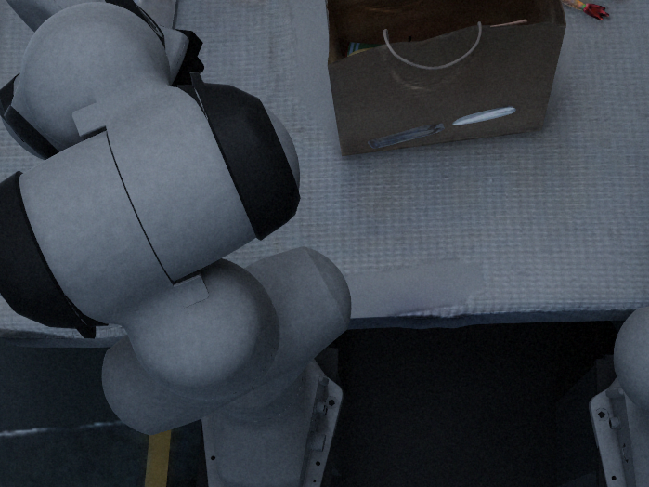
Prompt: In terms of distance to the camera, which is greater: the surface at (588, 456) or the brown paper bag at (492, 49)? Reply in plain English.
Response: The surface at (588, 456).

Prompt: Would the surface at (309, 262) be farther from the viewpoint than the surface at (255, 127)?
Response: Yes.

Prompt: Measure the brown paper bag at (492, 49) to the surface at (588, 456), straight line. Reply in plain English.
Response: 1.9 feet

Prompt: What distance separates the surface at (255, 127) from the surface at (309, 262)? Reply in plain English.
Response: It's about 1.1 feet.

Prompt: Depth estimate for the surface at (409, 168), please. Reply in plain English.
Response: Roughly 4.5 feet from the viewpoint.

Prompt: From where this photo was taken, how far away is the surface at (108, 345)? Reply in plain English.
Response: Somewhere near 4.6 feet.

